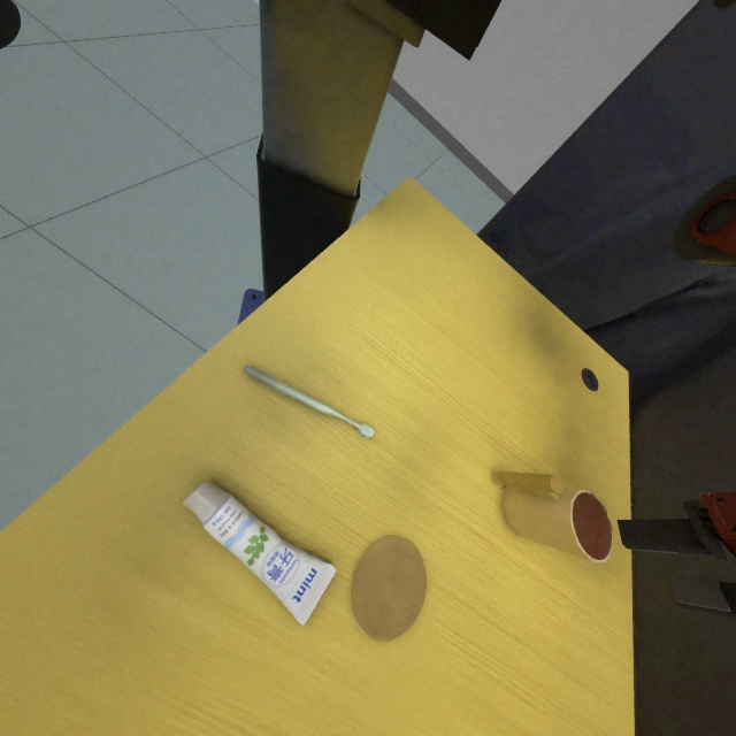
Q: Does the round brown coaster @ (377, 595) or the white toothpaste tube @ (263, 547) sit farther from the camera?
A: The round brown coaster, by depth.
Q: Which is further into the scene, the light green toothbrush @ (259, 375) or the beige cup @ (527, 499)?
A: Looks like the beige cup.
Q: Depth check: is point (560, 708) in front of point (223, 508) from the camera's point of view?
A: Nope.
Q: What's the straight distance from the round brown coaster @ (377, 595) over to the beige cup @ (527, 499)? I need it in centimetres.
A: roughly 24.1 cm
Q: Is point (16, 723) more distant from the camera than 8.8 cm?
A: Yep.
